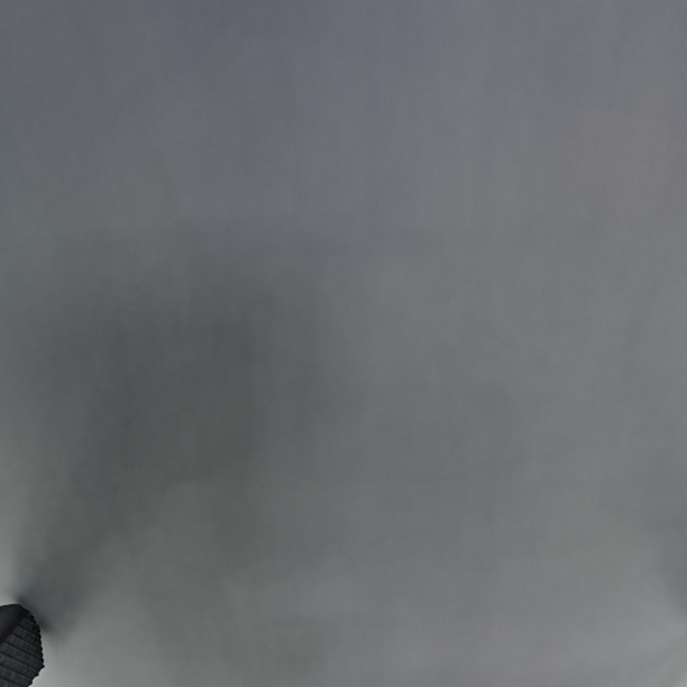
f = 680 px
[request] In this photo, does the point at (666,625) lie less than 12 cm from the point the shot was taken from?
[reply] yep
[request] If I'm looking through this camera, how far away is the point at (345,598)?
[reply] approx. 6.9 cm
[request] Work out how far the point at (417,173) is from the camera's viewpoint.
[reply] approx. 4.0 cm
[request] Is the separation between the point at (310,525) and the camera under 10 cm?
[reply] yep
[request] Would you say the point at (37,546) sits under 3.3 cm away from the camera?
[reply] nope
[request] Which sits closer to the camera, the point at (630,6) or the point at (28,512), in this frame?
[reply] the point at (630,6)
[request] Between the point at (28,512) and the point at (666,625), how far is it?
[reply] approx. 7.7 cm
